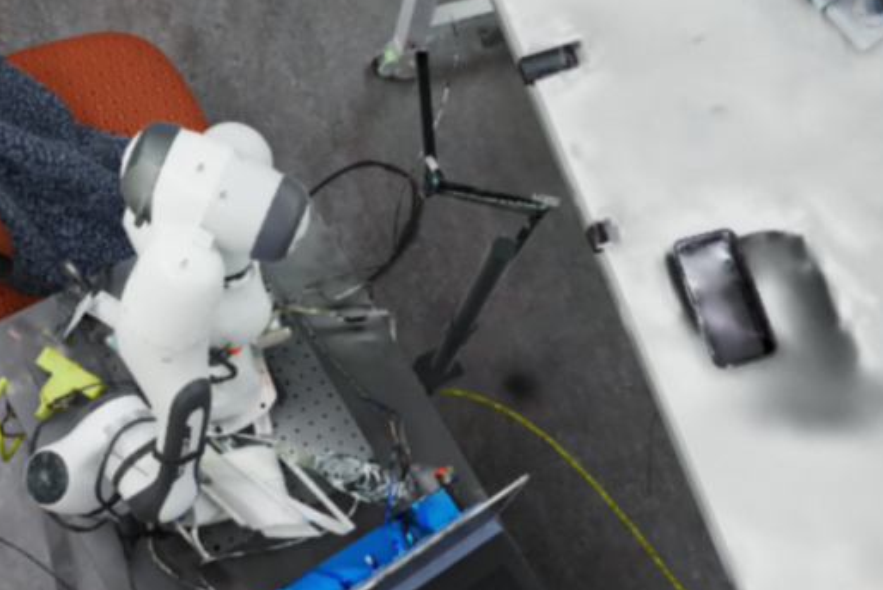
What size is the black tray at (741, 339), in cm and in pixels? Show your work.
True size ≈ 23.2 cm
Opposite edges: (702, 233), (748, 362)
Apparent size = √((748 - 702)² + (362 - 233)²) = 137 px
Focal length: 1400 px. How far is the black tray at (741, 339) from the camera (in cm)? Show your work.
Distance from the camera = focal length × true size / apparent size = 1400 × 23.2 / 137 = 237.1 cm
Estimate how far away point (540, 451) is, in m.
3.07
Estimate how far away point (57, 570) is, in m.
2.86
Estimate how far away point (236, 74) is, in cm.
322.5
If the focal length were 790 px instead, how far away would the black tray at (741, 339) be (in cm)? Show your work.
Distance from the camera = focal length × true size / apparent size = 790 × 23.2 / 137 = 133.8 cm
